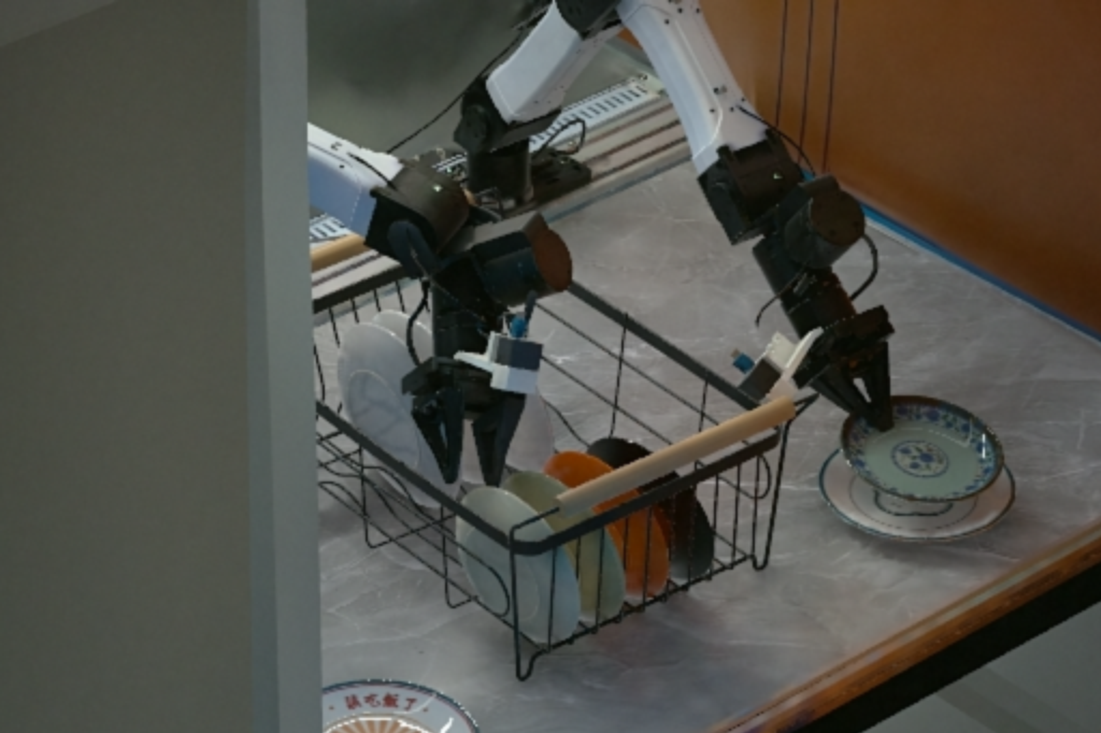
In the real world, how wide is the pale green patterned plate at pixel <919, 441>? I need it in m. Answer: Probably around 0.15m.
How far off is the black dish rack at pixel <758, 418> from the pale green patterned plate at pixel <919, 441>? I need it in m. Answer: It's about 0.30m.
depth from camera for the pale green patterned plate at pixel <919, 441>
I need it in m. Answer: Approximately 4.76m.
How far away from the viewer does the black dish rack at pixel <758, 418> sit? I need it in m. Answer: It's roughly 4.50m from the lens.
